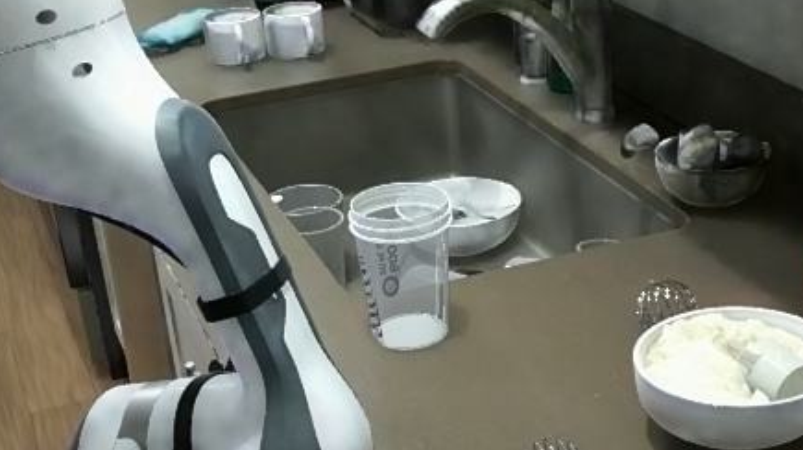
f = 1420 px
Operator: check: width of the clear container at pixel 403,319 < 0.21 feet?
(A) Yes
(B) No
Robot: B
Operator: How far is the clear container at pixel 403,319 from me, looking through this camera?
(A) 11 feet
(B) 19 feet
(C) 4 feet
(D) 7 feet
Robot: C
